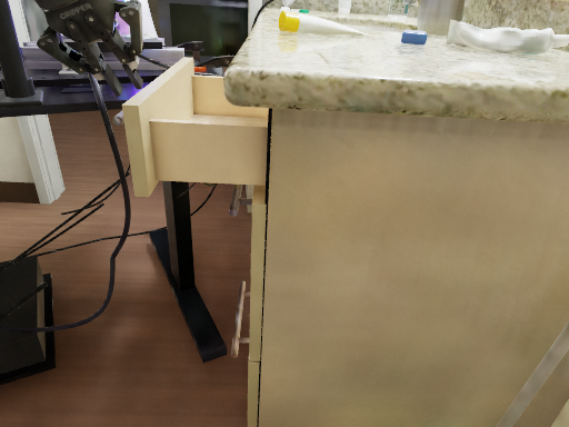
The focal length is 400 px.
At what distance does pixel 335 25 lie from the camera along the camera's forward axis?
2.307 ft

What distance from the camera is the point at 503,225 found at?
1.656 feet

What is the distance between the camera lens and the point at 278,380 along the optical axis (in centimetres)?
64.5

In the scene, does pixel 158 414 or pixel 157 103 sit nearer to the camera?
pixel 157 103

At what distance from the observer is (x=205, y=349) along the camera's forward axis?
1.054m

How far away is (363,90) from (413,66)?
11.0cm

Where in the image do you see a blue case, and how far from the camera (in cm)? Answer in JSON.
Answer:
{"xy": [413, 36], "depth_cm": 64.5}

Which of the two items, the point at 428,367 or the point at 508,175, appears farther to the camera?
the point at 428,367

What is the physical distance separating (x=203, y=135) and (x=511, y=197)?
377mm

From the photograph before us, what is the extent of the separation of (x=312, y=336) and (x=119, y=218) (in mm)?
1351

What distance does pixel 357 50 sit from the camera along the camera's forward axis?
547 millimetres

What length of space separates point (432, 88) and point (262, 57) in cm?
18.7

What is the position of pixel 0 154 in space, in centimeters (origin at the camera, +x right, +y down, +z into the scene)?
(-118.5, -24.8, 167.4)

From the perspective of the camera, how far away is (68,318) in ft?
3.938

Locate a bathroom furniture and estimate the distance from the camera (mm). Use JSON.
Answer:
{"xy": [252, 379], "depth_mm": 644}

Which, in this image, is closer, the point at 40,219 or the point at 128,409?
the point at 128,409

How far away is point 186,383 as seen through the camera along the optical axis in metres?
1.032

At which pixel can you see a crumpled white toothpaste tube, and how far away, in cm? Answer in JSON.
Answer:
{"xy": [516, 38], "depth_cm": 59.6}

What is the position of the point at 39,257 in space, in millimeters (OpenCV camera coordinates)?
(-885, 158, 1448)

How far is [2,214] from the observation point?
1689 mm
